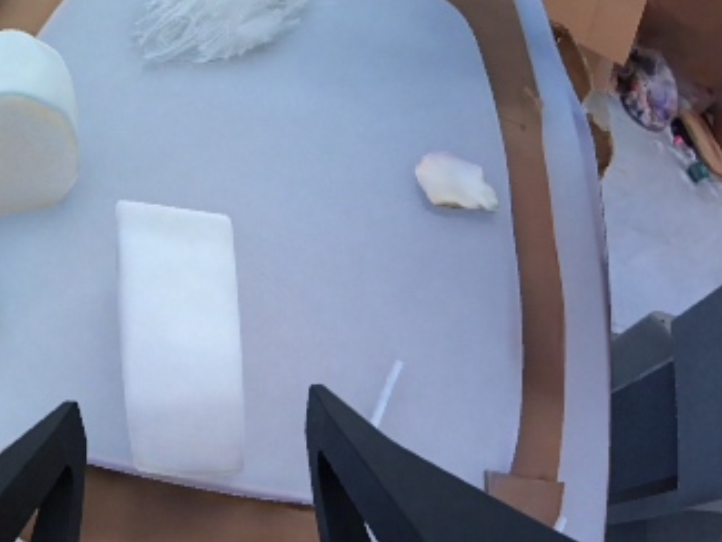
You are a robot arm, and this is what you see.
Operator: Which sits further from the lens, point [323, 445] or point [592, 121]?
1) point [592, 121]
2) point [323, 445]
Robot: 1
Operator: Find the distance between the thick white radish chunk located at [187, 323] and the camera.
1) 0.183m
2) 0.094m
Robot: 2
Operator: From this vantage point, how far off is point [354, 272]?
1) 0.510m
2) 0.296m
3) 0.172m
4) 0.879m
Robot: 3
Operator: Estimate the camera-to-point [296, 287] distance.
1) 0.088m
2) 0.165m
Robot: 2
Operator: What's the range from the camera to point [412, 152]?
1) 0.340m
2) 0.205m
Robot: 2
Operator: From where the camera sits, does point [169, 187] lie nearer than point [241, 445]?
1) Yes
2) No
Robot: 2
